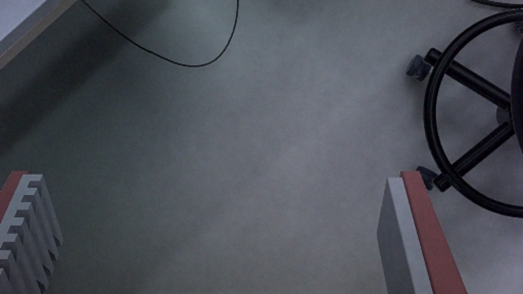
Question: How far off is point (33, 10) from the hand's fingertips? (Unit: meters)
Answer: about 0.326 meters

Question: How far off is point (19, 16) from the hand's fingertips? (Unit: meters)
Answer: about 0.329 meters

